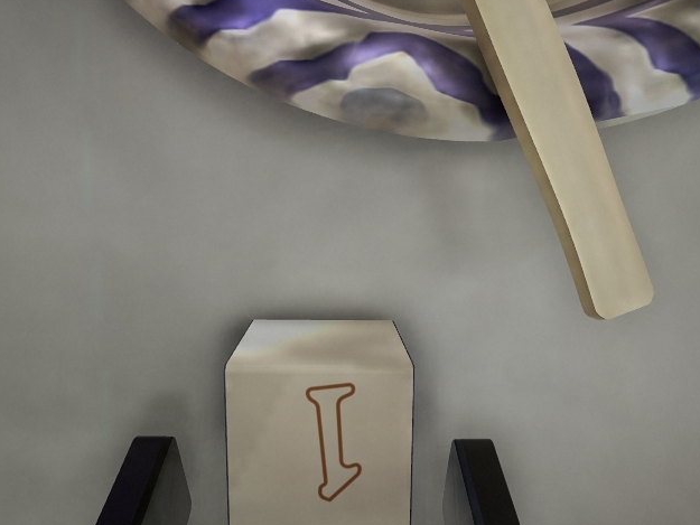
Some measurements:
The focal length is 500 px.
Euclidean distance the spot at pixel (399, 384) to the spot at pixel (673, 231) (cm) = 7
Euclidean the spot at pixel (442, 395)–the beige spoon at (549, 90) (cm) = 7
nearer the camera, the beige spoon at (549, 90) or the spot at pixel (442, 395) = beige spoon at (549, 90)
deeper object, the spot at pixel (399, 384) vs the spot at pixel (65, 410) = spot at pixel (65, 410)
